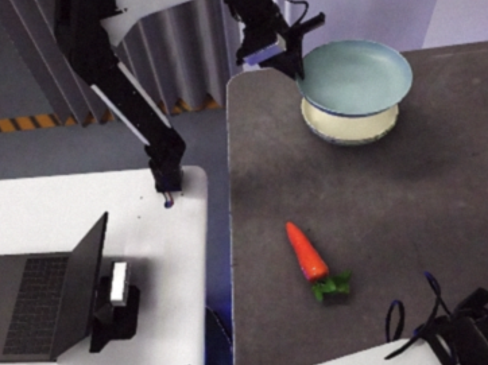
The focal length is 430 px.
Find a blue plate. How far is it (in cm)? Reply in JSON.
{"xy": [343, 84], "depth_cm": 78.7}
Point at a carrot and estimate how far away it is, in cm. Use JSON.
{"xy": [317, 268], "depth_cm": 74.1}
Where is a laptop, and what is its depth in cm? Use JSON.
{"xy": [26, 321], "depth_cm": 80.4}
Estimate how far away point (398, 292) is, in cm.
73.7
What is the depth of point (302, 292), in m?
0.765
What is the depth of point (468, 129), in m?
0.889
